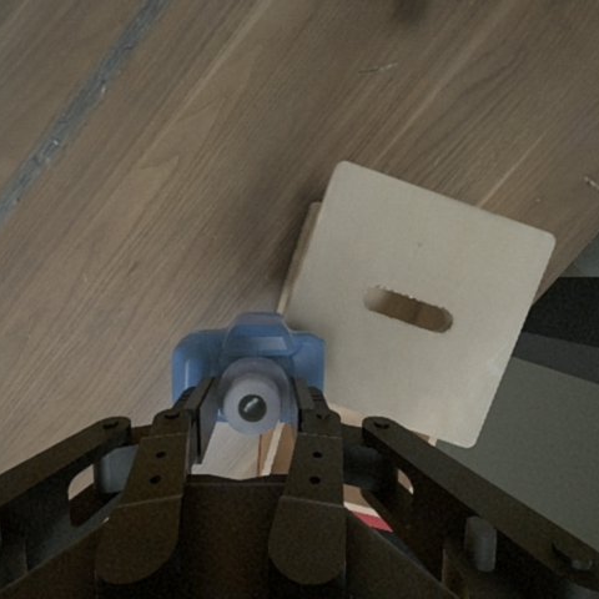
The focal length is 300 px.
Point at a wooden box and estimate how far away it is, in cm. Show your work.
Pixel: (447, 273)
Edge pixels: (365, 414), (443, 194)
Size in the image = sqrt((443 - 365)^2 + (414 - 194)^2) = 233 px
Physical size ≈ 14.8 cm
Distance from the camera = focal length * physical size / size in the image = 300 * 14.8 / 233 = 19.1 cm
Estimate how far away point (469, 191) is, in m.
0.297
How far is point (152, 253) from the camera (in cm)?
29.9
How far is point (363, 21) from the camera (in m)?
0.285
